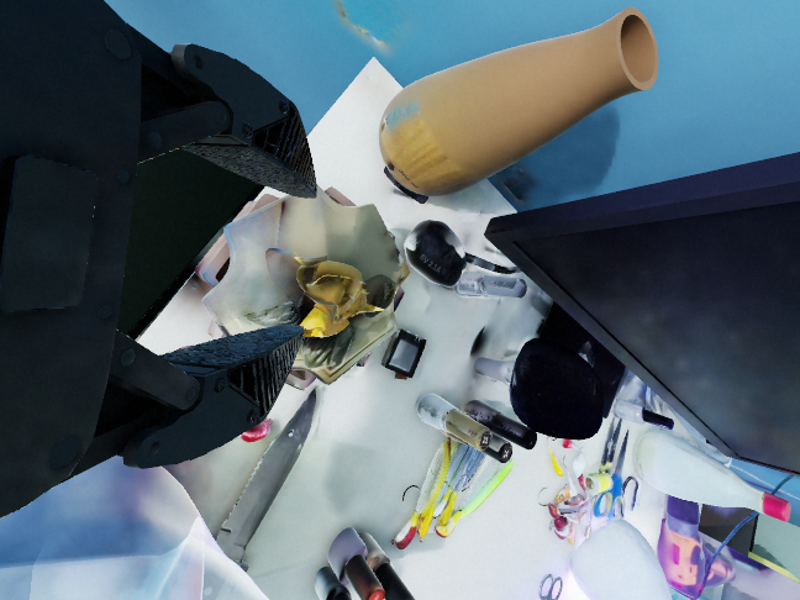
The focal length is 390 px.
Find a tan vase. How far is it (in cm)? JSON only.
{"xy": [495, 98], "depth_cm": 25.6}
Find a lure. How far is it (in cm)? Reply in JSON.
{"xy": [475, 498], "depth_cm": 42.8}
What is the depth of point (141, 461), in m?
0.092
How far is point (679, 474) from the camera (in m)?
0.569
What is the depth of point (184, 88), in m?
0.103
